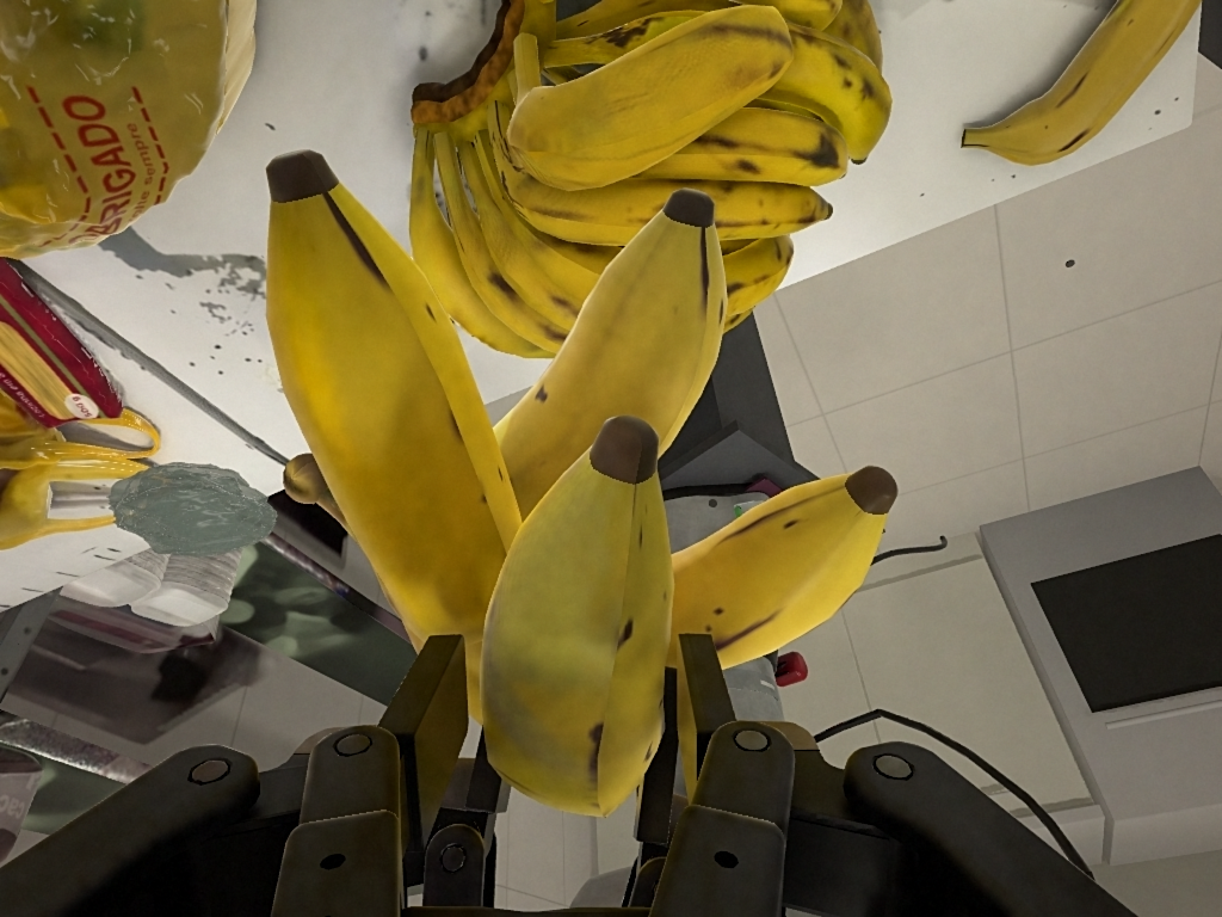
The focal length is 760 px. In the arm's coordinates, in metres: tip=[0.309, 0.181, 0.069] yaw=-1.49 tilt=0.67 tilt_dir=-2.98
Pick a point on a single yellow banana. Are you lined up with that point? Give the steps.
Single yellow banana: pixel (1086, 80)
Spot straight below the gripper: (571, 630)
Gap right in the picture ≈ 0.287 m
Gap up in the picture ≈ -0.037 m (measured parallel to the ground, though from here the point appears above the landing spot)
Picture right, in the arm's axes = (cos(yaw), sin(yaw)) = (cos(-1.49), sin(-1.49)) = (0.081, -0.997)
Picture up, in the arm's axes = (-sin(yaw), cos(yaw)) = (0.997, 0.081)
Move = gap right * picture right + gap up * picture up = 0.287 * (0.081, -0.997) + (-0.037) * (0.997, 0.081) = (-0.014, -0.289) m
Goal = tip + move = (0.309, 0.181) + (-0.014, -0.289) = (0.295, -0.108) m
Length of the move = sqrt((-0.014)^2 + (-0.289)^2) = 0.289 m
Lined up (within 0.02 m)? 0.289 >= 0.02, so no
